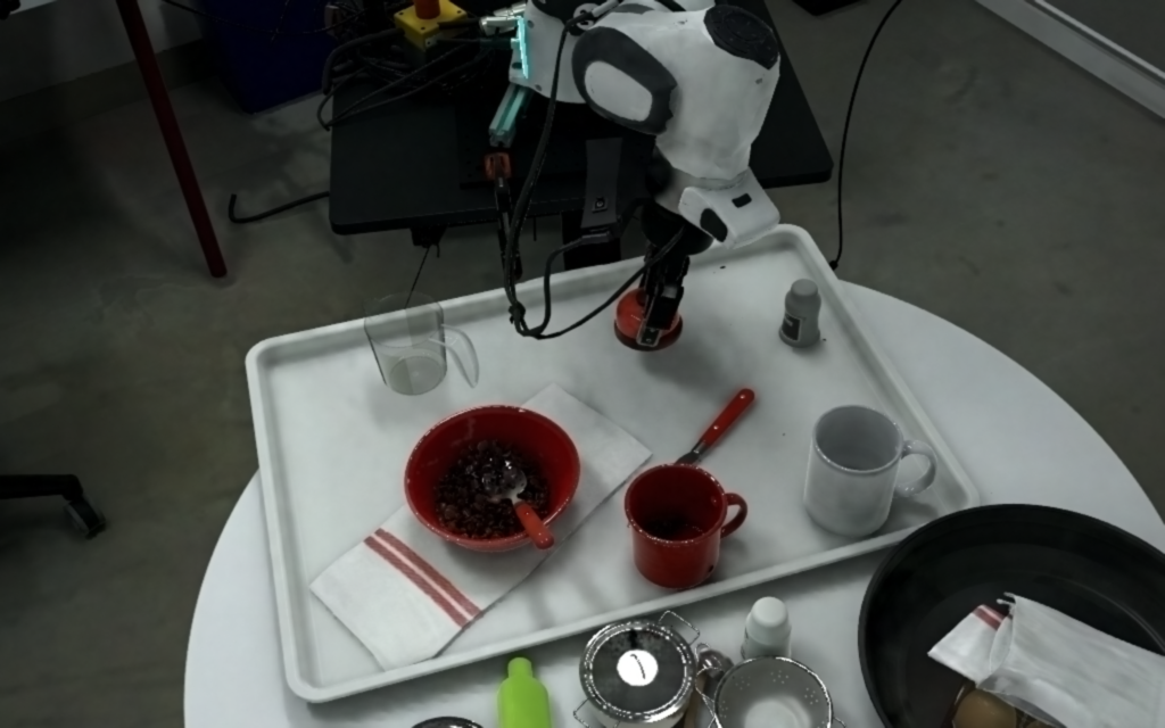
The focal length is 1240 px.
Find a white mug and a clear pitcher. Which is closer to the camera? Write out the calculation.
White mug: at (850, 493), depth ≈ 111.4 cm
Clear pitcher: at (395, 338), depth ≈ 133.1 cm
Comparison: 111.4 < 133.1
Closer to the camera: white mug
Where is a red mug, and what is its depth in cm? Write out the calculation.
Position in the image: (653, 499)
Endpoints: (641, 575), (706, 472)
Size in the image = sqrt((706 - 641)^2 + (575 - 472)^2) = 122 px
Real size ≈ 11.2 cm
Distance = focal length * real size / size in the image = 1240 * 11.2 / 122 = 113.8 cm
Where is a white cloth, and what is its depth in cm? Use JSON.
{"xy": [1039, 640], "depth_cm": 97.9}
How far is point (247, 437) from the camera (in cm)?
225.3
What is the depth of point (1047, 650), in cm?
97.1
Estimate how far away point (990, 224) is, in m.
2.56
